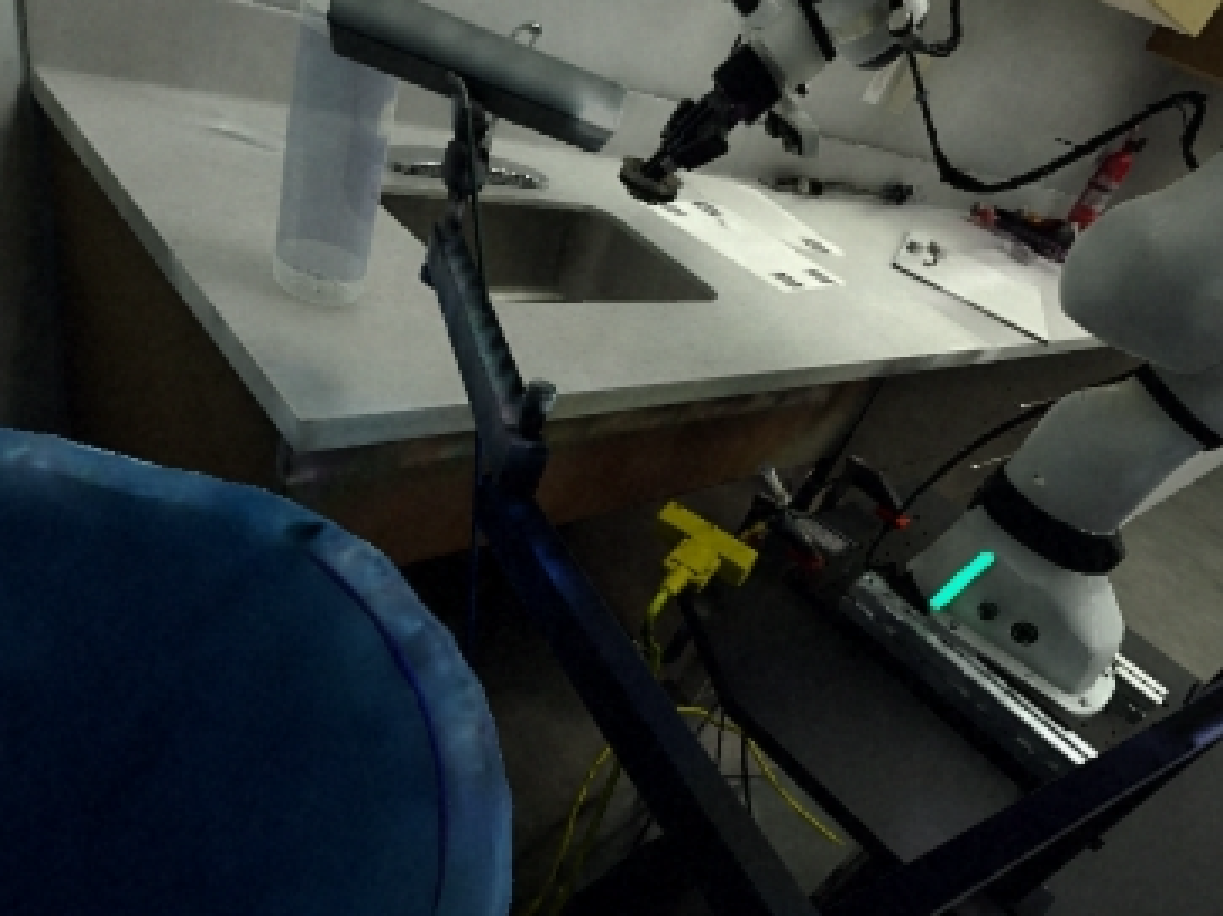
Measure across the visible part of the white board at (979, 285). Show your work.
Real size ≈ 30.3 cm
Edges: (900, 246), (1043, 318)
Size in pixels = √((1043 − 900)² + (318 − 246)²) = 160 px
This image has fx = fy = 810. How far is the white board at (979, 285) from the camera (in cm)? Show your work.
Depth = focal length × real size / size in pixels = 810 × 30.3 / 160 = 153.4 cm
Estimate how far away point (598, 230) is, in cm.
116.0
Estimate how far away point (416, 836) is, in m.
0.42
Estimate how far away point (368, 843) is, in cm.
45.9
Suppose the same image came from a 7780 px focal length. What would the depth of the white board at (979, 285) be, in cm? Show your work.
Depth = focal length × real size / size in pixels = 7780 × 30.3 / 160 = 1473.3 cm
